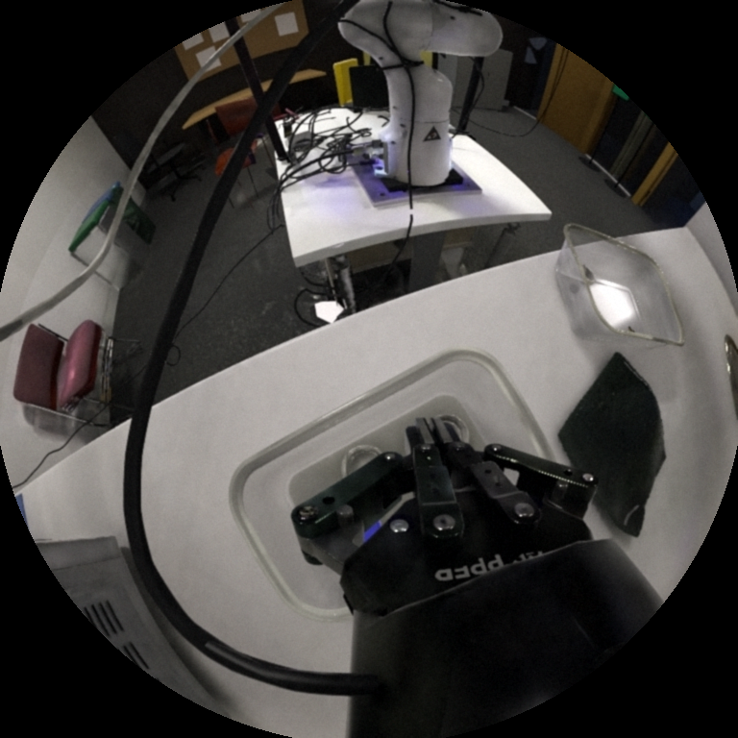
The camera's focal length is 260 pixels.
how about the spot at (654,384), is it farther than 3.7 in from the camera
Yes.
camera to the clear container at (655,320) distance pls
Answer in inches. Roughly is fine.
About 6 in.
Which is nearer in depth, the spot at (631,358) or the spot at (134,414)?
The spot at (134,414).
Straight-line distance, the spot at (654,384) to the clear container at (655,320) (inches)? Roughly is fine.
About 3 in.
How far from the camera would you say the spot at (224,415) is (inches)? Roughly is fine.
About 7 in.
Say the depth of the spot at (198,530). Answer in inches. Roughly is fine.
About 6 in.
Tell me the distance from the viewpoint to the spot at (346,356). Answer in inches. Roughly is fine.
About 8 in.
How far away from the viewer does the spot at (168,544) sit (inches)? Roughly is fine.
About 6 in.
